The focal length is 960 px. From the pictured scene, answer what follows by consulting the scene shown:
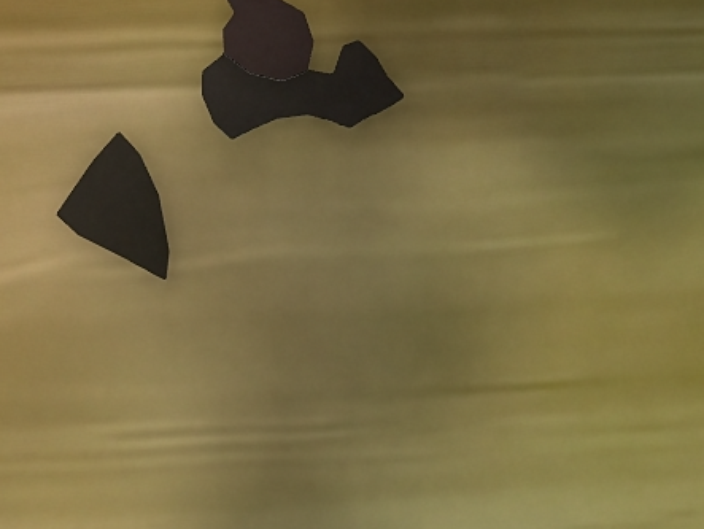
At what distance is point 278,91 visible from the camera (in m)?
0.319

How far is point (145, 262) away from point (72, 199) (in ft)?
0.104

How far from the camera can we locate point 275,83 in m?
0.319

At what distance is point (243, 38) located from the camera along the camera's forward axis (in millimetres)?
318

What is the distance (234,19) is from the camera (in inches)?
12.55

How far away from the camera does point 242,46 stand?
31.7 centimetres

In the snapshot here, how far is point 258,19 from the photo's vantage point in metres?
0.320

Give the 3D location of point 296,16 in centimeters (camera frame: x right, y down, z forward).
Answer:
(-1.9, -8.3, 32.1)

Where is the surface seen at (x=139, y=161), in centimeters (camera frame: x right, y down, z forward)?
(-7.0, -3.4, 31.4)

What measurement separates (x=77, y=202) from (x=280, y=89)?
0.076m

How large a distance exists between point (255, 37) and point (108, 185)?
69 mm

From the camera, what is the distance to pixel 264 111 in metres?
0.318

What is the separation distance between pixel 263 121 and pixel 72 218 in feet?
0.229

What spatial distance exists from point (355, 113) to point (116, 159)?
0.080 metres

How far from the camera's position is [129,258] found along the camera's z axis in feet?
1.020

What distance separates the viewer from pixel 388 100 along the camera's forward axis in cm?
32.1

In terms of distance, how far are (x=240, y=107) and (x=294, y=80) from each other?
0.066 feet

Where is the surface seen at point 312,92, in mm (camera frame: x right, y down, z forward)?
(-13, -57, 320)
